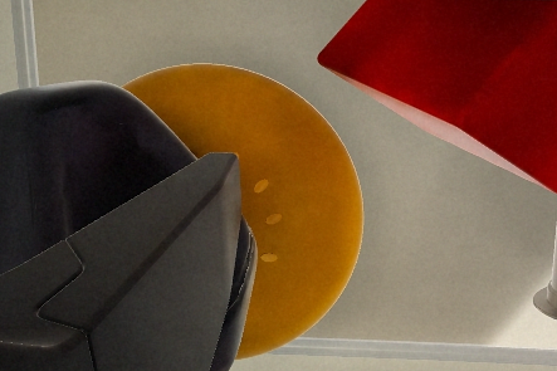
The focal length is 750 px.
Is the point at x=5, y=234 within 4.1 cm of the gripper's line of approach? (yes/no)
No
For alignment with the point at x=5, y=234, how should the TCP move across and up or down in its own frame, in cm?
Left 6.5 cm, down 1.3 cm
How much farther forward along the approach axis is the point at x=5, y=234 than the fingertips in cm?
0.7 cm
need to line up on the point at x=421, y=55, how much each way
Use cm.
Right 0.5 cm, up 0.9 cm
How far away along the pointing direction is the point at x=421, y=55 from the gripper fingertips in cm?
3.3 cm
